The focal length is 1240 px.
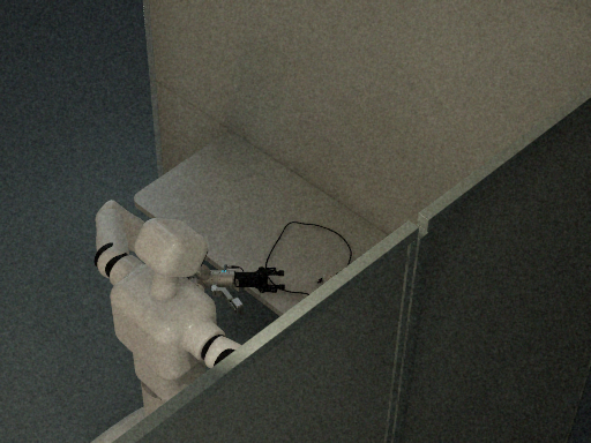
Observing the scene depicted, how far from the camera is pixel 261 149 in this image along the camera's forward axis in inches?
171.83

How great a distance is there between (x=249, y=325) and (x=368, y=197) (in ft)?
3.114

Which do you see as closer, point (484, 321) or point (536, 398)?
point (484, 321)

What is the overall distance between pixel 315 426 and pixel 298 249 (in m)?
1.623

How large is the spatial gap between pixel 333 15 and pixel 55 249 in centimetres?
186.5

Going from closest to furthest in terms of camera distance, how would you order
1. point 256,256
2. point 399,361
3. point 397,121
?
point 399,361 < point 397,121 < point 256,256

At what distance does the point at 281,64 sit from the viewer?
4008 millimetres

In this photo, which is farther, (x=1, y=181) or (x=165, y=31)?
(x=1, y=181)

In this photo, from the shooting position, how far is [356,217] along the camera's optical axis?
13.620 ft

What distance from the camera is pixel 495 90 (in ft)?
11.071

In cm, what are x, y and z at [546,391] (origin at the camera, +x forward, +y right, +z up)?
(351.0, 71.0, -48.2)

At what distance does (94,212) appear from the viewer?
5173 mm

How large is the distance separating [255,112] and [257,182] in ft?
0.795

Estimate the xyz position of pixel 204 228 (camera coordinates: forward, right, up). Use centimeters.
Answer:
(410.3, -30.0, -2.5)

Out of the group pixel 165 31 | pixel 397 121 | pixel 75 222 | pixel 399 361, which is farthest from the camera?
pixel 75 222

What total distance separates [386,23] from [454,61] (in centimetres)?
24.6

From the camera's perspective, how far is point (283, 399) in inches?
89.75

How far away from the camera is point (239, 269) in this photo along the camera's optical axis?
398.3cm

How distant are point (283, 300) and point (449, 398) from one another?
3.441ft

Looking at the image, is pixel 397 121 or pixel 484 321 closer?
pixel 484 321

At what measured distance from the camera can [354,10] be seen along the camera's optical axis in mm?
3610

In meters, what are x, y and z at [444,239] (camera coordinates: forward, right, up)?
(2.419, 0.291, -0.035)

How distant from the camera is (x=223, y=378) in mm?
2054
